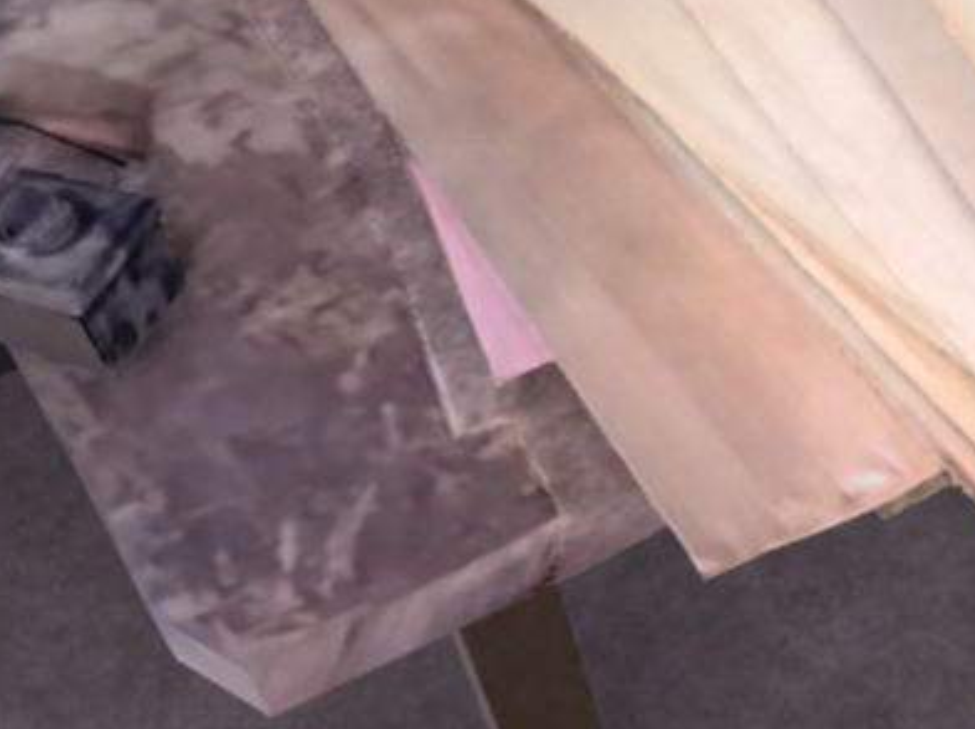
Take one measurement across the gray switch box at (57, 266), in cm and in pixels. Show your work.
Actual span ≈ 8.5 cm
Endpoints: (32, 351), (83, 181)
Span in pixels = sqrt((83 - 32)^2 + (351 - 181)^2) = 177 px
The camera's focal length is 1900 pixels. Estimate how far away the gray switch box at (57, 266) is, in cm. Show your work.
Distance = focal length * actual span / span in pixels = 1900 * 8.5 / 177 = 91.2 cm
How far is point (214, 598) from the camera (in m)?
0.799
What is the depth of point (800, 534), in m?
0.706
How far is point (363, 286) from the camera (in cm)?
91.5
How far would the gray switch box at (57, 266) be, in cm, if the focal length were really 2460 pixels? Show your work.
Distance = focal length * actual span / span in pixels = 2460 * 8.5 / 177 = 118.1 cm
